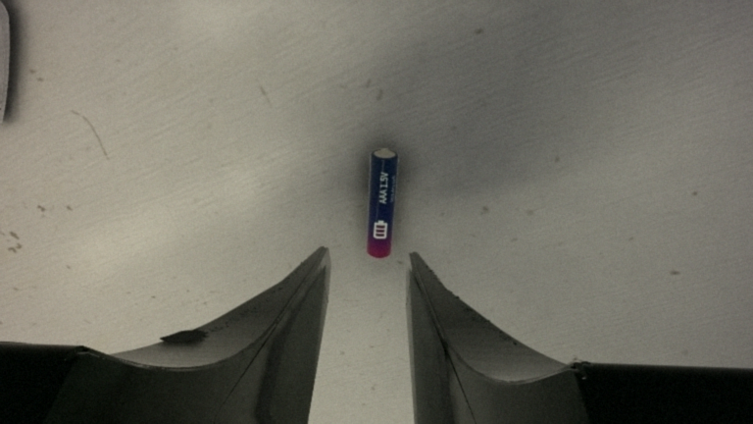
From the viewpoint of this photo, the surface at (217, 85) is 146 millimetres away.
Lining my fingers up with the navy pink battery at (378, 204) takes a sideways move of 4 millimetres to the right.
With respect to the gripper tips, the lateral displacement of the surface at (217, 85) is 53 millimetres to the left.
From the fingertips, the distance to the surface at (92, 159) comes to 111 millimetres.
